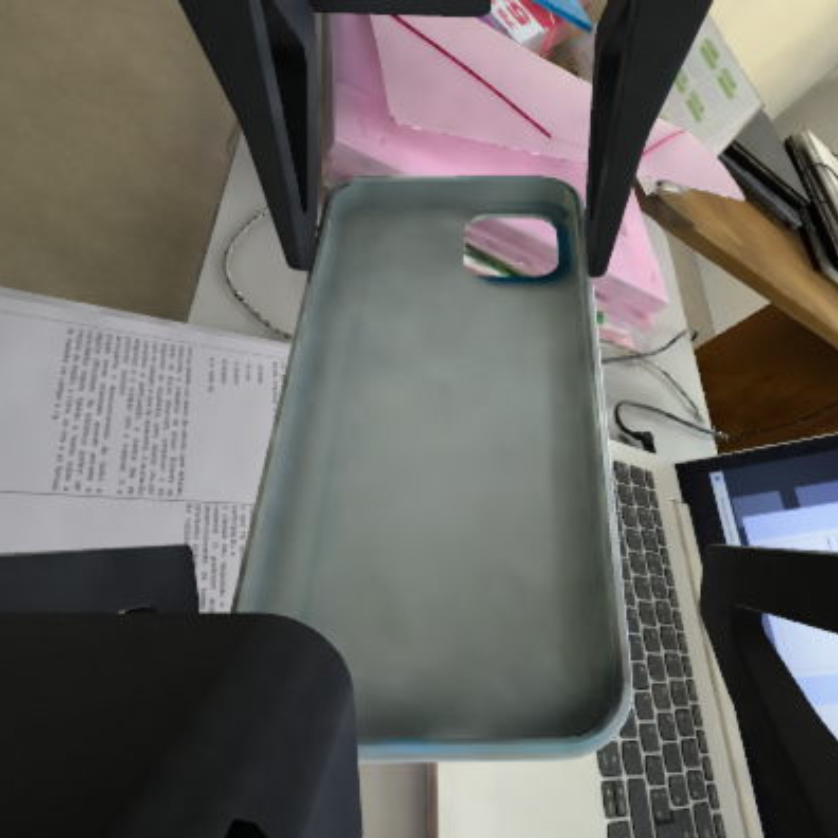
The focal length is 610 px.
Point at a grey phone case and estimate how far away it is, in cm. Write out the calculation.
Location: (508, 538)
Opposite edges: (262, 470), (611, 467)
Size in the image = √((611 - 262)² + (470 - 467)²) = 349 px
True size ≈ 7.7 cm
Depth = focal length × true size / size in the image = 610 × 7.7 / 349 = 13.5 cm
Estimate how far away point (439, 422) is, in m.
0.154
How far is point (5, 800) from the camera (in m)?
0.026
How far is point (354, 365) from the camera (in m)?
0.163
